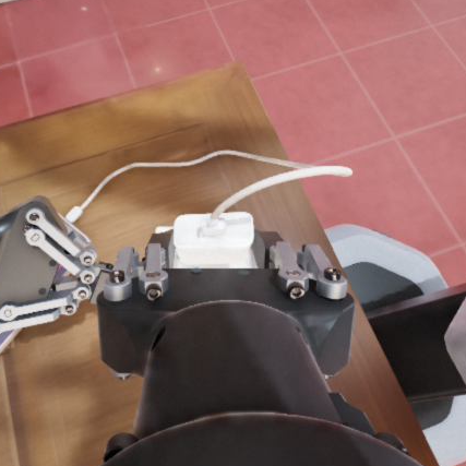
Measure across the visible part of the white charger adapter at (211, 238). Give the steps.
Physical size ≈ 4.9 cm
Opposite edges: (173, 239), (253, 237)
Size in pixels = √((253 − 173)² + (239 − 237)²) = 80 px
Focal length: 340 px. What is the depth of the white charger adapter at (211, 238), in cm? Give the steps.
Depth = focal length × physical size / size in pixels = 340 × 4.9 / 80 = 20.8 cm
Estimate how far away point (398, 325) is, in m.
0.522
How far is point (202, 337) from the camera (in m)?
0.079
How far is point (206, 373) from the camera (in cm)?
6.7
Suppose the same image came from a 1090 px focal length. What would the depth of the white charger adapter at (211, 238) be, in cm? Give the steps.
Depth = focal length × physical size / size in pixels = 1090 × 4.9 / 80 = 66.8 cm
